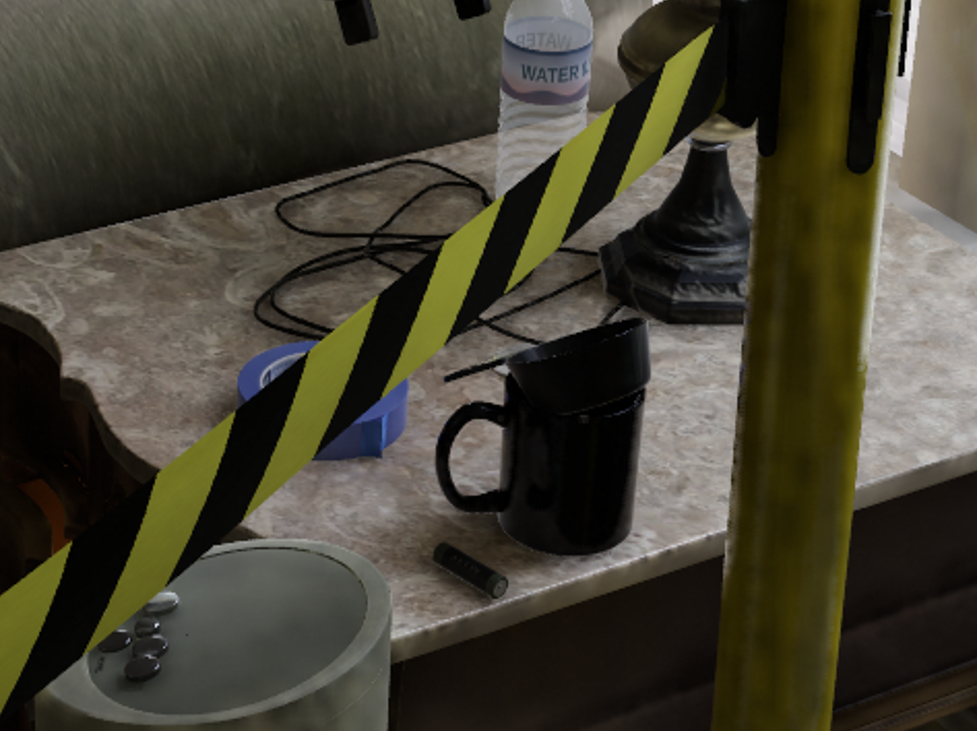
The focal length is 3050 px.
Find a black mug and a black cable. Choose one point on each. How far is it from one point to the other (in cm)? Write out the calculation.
Black mug: pixel (564, 492), depth ≈ 177.3 cm
Black cable: pixel (484, 195), depth ≈ 220.5 cm
Gap across the image ≈ 17.9 cm
Depth gap = 220.5 - 177.3 = 43.2 cm
Total distance = sqrt(gap across the image^2 + depth gap^2) = sqrt(17.9^2 + 43.2^2) = 46.8 cm
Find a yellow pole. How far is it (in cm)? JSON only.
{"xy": [804, 504], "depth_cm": 152.2}
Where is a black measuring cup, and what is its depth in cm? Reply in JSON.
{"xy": [579, 374], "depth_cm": 173.5}
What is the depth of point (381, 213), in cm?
219.3
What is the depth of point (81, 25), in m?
2.165
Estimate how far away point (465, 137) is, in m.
2.347
